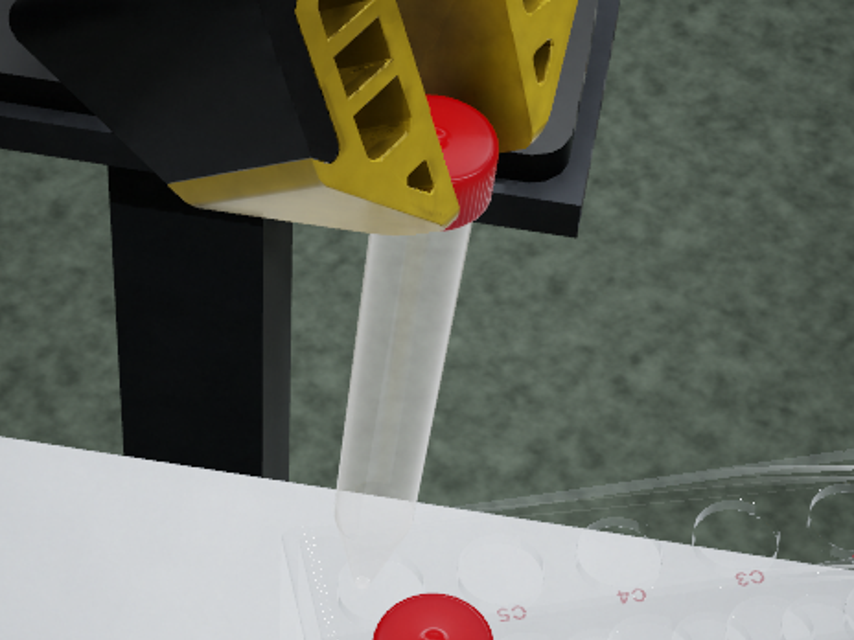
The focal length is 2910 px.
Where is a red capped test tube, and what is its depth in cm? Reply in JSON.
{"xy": [387, 355], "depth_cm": 48.9}
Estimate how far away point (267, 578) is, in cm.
65.0
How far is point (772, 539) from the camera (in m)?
1.41
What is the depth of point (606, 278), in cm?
151.9
